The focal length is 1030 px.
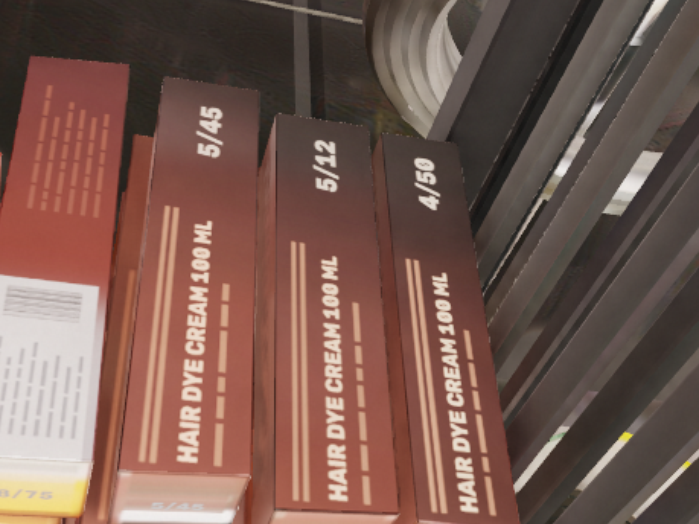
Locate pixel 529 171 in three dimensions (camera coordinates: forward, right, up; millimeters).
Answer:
(394, 69, 35)

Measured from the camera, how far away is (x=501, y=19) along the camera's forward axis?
418 millimetres

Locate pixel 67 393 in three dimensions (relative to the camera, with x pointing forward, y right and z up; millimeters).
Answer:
(315, -87, -41)

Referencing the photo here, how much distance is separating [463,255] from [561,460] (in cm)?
8.7

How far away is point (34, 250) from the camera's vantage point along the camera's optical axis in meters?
0.349

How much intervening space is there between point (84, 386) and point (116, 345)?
0.059m

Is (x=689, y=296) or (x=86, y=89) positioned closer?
(x=689, y=296)

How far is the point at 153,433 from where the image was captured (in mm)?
313

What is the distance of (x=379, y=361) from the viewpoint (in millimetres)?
356

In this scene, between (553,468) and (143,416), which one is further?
(553,468)

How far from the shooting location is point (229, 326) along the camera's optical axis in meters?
0.348

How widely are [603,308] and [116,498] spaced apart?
162 millimetres

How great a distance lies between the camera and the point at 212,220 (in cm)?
37.9

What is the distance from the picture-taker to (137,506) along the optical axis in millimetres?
321

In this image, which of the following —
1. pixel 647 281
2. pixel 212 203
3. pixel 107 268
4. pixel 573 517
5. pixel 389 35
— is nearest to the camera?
pixel 647 281

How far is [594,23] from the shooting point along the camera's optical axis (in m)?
0.357

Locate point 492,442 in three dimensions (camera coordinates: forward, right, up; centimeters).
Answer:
(34.7, 4.9, -6.1)

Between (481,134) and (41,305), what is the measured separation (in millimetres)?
215

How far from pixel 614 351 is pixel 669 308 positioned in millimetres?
26

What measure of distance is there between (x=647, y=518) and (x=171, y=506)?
0.152 metres

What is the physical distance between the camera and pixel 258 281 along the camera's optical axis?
1.343ft

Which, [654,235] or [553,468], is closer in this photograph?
[654,235]

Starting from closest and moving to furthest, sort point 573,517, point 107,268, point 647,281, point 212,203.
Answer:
1. point 647,281
2. point 573,517
3. point 107,268
4. point 212,203
